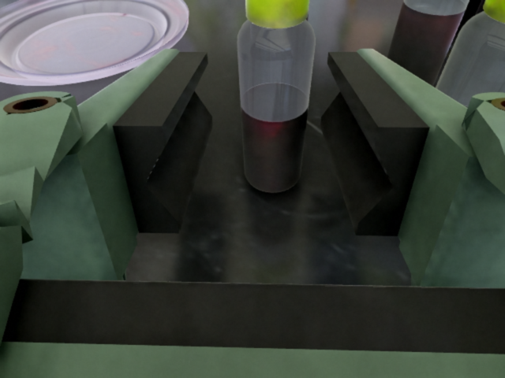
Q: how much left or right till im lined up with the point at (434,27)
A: 4.9 centimeters to the right
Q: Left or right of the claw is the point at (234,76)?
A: left
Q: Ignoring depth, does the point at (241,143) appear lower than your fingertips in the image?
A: yes
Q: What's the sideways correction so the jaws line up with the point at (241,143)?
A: 0.9 centimeters to the left
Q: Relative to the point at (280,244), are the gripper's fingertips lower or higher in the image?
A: higher
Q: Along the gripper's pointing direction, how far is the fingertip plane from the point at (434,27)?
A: 1.6 centimeters
